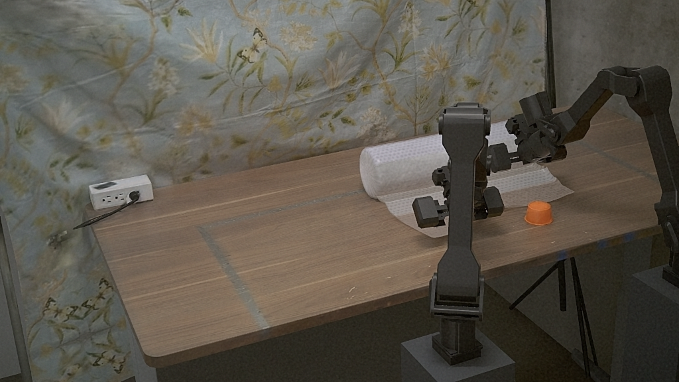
The distance from the camera to the white power strip box seen at (x=116, y=190) is 2.12 m.
The distance from the camera to pixel (x=281, y=346) is 3.13 m.
The distance from the camera to the orange cup seen at (x=535, y=215) is 1.94 m.
The distance from the camera to pixel (x=640, y=18) is 2.41 m.
The distance from the camera to pixel (x=630, y=253) is 2.55 m.
The distance from the camera to pixel (x=94, y=253) is 2.19 m.
For pixel (x=46, y=32) versus pixel (x=538, y=375), closer to the camera is pixel (x=46, y=32).
The actual distance between the white power strip box seen at (x=116, y=190) and pixel (x=281, y=346) is close to 1.20 m.
